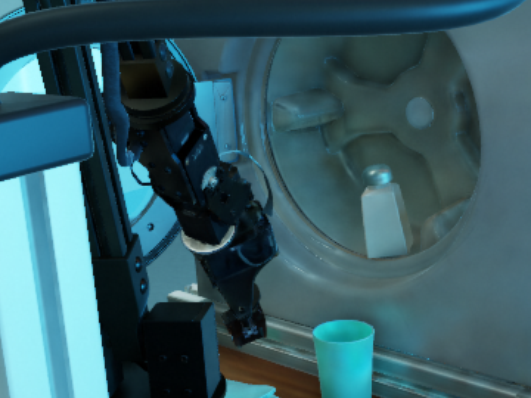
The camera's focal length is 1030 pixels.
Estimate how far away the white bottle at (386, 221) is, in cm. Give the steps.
Real size ~ 6.2 cm
Endpoints: (382, 184), (390, 256)
Size in the image = sqrt((390 - 382)**2 + (256 - 184)**2) = 72 px
Depth = focal length * real size / size in the image = 1030 * 6.2 / 72 = 88.7 cm
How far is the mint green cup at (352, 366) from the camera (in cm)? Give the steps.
Real size ~ 4.2 cm
Endpoints: (318, 366), (371, 366)
Size in the image = 371 - 318 = 53 px
Depth = focal length * real size / size in the image = 1030 * 4.2 / 53 = 81.6 cm
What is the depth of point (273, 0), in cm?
29.1
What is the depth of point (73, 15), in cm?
30.0
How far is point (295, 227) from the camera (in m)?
0.93
